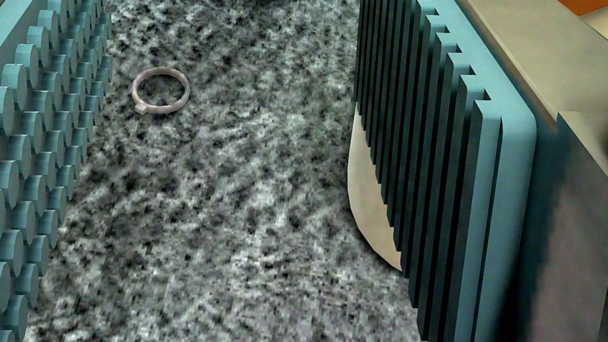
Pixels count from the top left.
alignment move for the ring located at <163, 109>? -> Left 2.7 cm, down 9.6 cm
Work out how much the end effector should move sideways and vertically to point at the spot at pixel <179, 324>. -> Left 1.9 cm, down 13.2 cm
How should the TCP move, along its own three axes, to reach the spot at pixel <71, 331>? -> Left 4.9 cm, down 13.1 cm, forward 12.4 cm
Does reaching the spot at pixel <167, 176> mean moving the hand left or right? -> Left
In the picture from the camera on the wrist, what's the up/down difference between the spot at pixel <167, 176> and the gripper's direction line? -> Down 11.0 cm
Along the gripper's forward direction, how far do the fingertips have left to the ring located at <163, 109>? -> 19.8 cm
